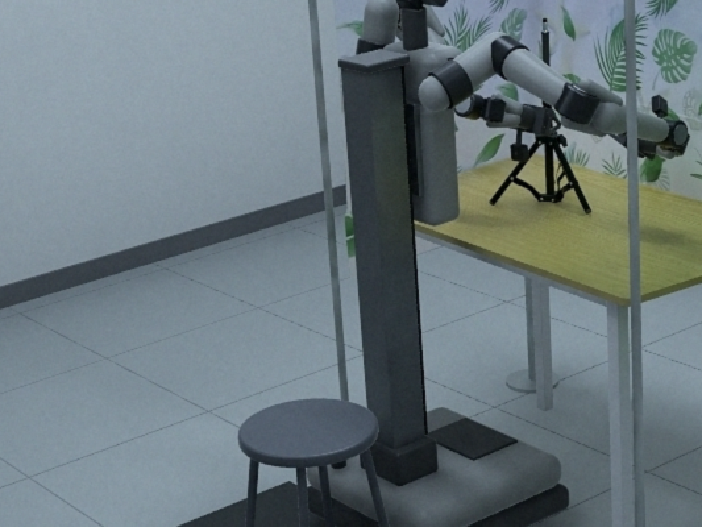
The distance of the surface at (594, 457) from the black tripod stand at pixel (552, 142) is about 3.0 ft.
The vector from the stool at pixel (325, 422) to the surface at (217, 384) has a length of 4.8 ft.
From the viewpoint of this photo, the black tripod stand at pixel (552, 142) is 14.5 ft away.
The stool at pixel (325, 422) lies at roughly 13.1 ft from the camera.
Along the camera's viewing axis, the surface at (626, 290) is 12.7 ft out.
